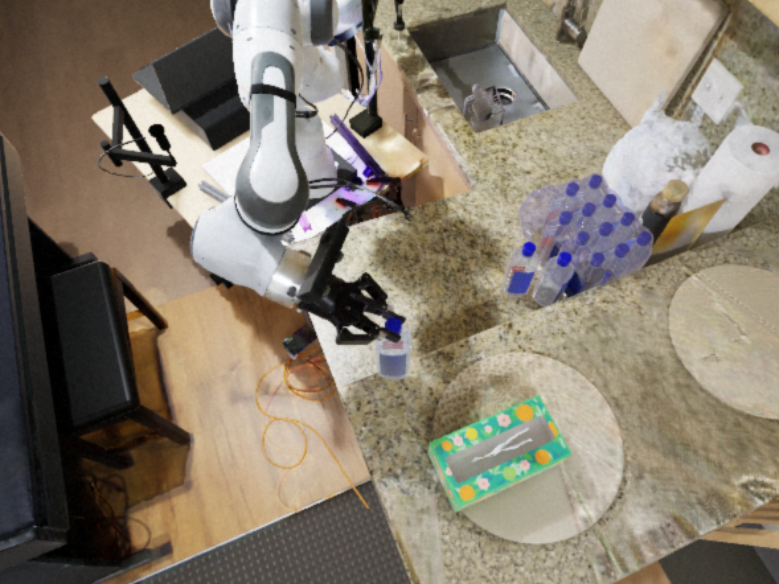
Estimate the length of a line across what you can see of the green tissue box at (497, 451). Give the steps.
Real size ≈ 23.3 cm
Opposite edges: (439, 478), (555, 425)
Size in the image = sqrt((555 - 439)^2 + (478 - 425)^2) = 128 px
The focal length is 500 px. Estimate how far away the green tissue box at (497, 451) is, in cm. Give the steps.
Distance from the camera = focal length * real size / size in the image = 500 * 23.3 / 128 = 91.0 cm
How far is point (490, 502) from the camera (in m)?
0.945
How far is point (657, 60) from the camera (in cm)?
137.8
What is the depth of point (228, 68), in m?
1.581
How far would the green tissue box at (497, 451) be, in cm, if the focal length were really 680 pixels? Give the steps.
Distance from the camera = focal length * real size / size in the image = 680 * 23.3 / 128 = 123.8 cm
